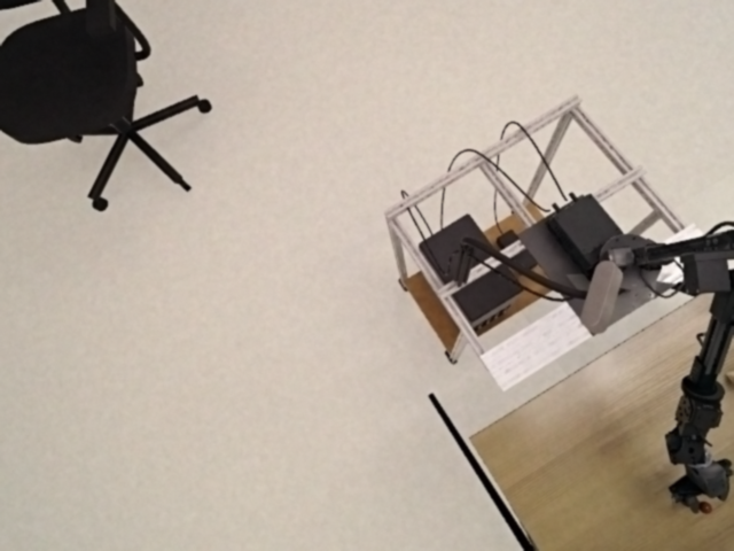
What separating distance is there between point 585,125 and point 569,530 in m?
0.82

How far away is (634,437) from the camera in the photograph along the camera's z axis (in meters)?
0.84

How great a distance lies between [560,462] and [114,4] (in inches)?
63.60

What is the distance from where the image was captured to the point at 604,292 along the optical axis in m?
0.57

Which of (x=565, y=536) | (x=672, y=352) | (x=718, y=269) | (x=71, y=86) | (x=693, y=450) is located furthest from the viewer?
(x=71, y=86)

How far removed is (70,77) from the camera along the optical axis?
154.6 cm

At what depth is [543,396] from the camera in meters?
0.88

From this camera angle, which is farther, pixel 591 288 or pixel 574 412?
pixel 574 412

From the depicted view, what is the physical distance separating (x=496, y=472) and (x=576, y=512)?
0.15 m

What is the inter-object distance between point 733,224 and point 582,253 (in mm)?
339

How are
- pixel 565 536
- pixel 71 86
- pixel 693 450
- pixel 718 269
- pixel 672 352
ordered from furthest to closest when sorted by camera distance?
1. pixel 71 86
2. pixel 672 352
3. pixel 565 536
4. pixel 693 450
5. pixel 718 269

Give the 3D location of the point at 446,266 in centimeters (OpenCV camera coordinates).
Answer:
(20.7, -2.2, 122.5)

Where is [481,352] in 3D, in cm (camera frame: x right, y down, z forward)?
(22.9, 15.6, 95.0)

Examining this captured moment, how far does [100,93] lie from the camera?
4.963 feet

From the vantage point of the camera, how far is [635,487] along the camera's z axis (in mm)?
825

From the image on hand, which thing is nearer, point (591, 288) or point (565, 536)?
point (591, 288)

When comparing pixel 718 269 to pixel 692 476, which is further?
pixel 692 476

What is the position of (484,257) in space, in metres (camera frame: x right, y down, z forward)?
(0.303, -0.046, 1.218)

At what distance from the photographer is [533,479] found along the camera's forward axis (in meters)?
0.85

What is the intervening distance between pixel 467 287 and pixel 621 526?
1.930 feet

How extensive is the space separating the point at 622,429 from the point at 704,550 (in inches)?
8.55

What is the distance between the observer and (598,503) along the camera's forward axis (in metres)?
0.83

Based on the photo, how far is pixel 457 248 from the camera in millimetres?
1234
